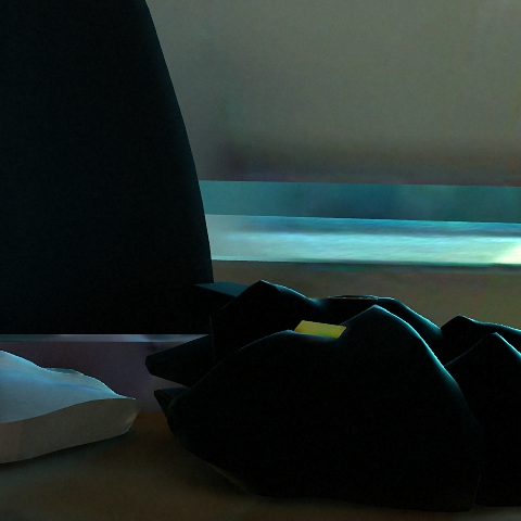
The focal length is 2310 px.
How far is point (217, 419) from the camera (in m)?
1.800
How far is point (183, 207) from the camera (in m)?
2.576
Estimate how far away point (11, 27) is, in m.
2.520
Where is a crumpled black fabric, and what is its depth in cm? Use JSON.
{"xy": [329, 397], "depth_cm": 180.3}
